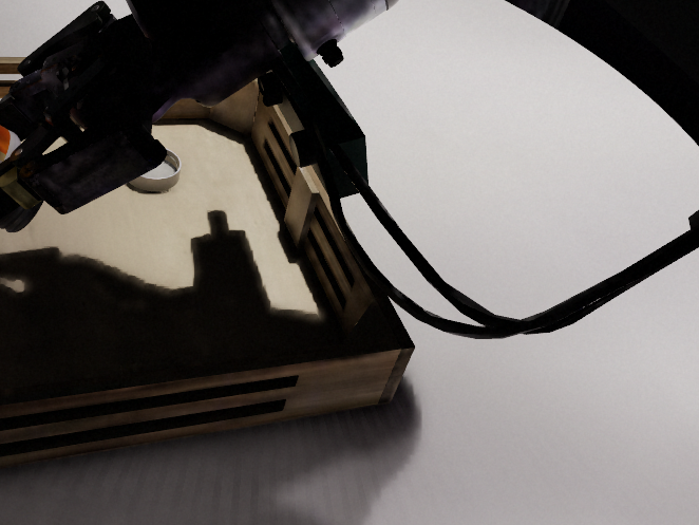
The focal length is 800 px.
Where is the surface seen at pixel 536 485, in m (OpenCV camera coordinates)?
(0.104, 0.124, 0.460)

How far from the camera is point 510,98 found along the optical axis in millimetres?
792

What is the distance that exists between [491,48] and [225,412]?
0.583 metres

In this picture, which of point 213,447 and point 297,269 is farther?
point 297,269

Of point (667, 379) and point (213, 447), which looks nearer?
point (213, 447)

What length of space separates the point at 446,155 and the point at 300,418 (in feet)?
1.035

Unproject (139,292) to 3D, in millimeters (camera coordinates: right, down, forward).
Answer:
(-128, 18, 486)

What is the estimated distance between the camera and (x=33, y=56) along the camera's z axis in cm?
42.4

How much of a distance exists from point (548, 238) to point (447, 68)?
25.4 centimetres

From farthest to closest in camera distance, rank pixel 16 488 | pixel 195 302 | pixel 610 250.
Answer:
pixel 610 250 → pixel 195 302 → pixel 16 488

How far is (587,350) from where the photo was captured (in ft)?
1.811

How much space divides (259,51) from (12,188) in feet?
0.428

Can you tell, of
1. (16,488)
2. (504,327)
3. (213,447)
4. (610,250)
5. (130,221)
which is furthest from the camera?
(610,250)

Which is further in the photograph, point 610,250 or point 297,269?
point 610,250

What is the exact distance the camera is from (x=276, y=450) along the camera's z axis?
1.420 feet

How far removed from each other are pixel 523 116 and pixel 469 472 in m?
0.419

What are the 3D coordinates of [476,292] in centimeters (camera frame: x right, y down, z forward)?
(8.8, 2.0, 56.8)

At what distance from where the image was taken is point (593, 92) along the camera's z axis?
33.34 inches

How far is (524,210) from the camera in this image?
65.5 centimetres

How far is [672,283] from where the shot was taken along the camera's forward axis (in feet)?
2.070

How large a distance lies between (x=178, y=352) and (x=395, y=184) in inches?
9.87

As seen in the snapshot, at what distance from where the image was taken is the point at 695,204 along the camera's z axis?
0.727m

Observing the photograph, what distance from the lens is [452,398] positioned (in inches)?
19.32
